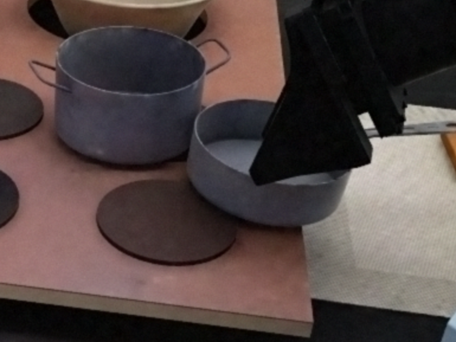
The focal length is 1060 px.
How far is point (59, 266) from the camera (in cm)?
68.3
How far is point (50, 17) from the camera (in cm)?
110.3
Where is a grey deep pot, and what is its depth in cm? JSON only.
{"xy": [115, 75], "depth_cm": 86.6}
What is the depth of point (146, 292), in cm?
66.6
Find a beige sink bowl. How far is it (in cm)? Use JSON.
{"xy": [81, 0], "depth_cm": 93.2}
